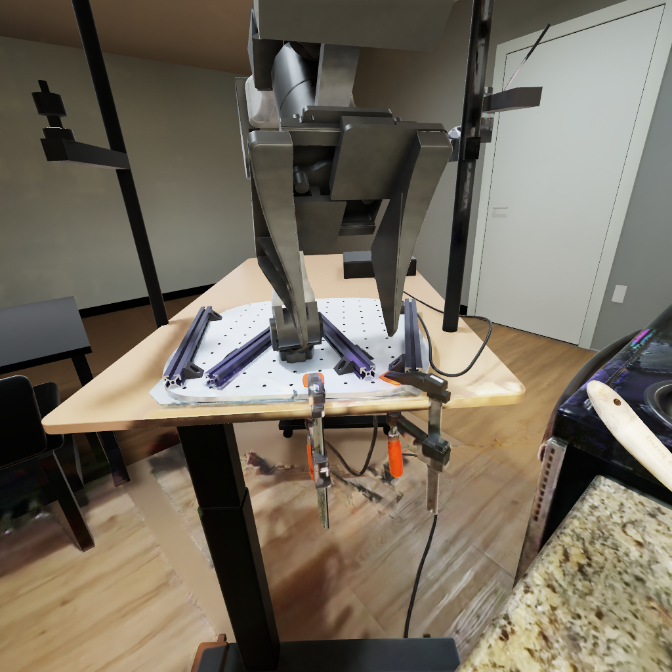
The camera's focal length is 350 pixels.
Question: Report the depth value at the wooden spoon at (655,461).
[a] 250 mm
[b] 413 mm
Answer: [a]

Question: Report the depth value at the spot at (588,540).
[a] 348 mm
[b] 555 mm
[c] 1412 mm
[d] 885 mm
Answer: [a]

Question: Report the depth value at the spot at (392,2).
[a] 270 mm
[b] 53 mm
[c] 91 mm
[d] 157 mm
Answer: [d]

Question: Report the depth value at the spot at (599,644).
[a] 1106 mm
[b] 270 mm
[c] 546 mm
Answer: [b]

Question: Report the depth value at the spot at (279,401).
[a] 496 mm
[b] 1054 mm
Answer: [a]

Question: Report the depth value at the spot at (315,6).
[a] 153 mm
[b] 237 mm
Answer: [a]

